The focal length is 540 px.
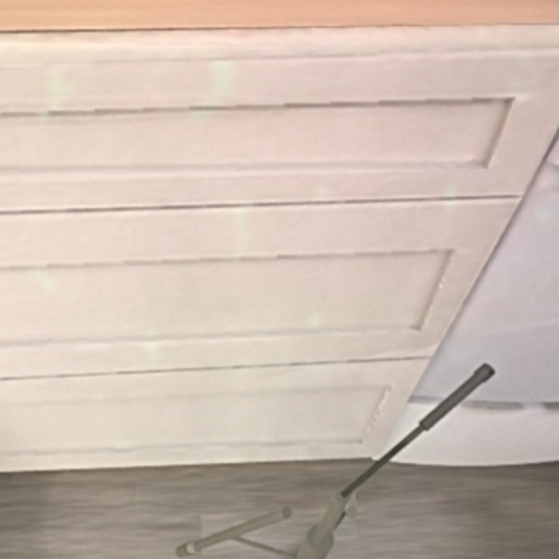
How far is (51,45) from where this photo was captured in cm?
43.3

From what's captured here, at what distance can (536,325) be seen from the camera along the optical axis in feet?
2.444

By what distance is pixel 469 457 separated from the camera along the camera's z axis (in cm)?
103.8

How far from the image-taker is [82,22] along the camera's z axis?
1.443ft

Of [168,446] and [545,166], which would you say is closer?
[545,166]

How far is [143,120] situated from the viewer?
481mm

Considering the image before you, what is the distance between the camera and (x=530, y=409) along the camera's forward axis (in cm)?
89.9

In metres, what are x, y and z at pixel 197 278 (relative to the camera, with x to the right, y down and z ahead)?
(-0.096, 0.003, 0.626)

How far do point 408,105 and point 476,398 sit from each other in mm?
540

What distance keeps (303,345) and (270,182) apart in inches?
10.59

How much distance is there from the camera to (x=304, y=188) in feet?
1.786

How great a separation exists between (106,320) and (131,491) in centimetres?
52.7

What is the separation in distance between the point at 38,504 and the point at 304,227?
0.812 meters

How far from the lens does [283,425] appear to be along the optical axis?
908mm

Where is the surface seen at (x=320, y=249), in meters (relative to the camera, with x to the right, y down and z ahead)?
(0.042, -0.027, 0.605)

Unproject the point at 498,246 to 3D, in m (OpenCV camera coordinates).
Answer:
(0.241, -0.029, 0.649)

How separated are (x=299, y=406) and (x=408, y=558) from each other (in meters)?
0.408

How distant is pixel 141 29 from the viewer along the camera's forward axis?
0.443 metres

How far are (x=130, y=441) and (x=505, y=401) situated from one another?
2.053ft
